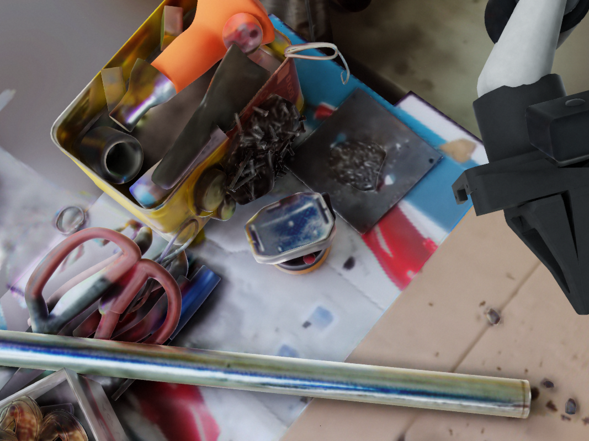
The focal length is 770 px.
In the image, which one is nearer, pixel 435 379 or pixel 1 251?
pixel 435 379

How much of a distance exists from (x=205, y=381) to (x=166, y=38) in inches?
11.52

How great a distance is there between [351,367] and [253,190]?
0.564ft

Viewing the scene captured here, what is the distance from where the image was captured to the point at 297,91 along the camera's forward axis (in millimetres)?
699

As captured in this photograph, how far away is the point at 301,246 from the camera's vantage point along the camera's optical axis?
2.034 ft

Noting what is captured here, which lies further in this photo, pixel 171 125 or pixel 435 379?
pixel 171 125

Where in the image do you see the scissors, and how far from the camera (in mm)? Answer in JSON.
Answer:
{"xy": [115, 286], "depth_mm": 647}

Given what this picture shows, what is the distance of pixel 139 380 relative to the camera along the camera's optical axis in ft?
2.190

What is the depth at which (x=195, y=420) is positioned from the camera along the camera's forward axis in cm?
65.1

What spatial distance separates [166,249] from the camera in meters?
0.657

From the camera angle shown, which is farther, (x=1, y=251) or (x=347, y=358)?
(x=1, y=251)

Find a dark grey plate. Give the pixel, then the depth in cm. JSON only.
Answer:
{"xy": [364, 169], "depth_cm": 69.8}

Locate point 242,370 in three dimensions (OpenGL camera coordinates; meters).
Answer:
(-0.042, -0.120, -0.614)

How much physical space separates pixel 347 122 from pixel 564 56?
11.97 inches

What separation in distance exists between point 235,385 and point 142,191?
0.569 feet

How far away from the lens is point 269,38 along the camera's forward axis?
0.659m

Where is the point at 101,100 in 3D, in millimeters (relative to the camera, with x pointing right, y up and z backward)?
(-172, 108, -682)

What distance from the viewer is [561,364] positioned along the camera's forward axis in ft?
2.066

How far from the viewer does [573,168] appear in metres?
0.457
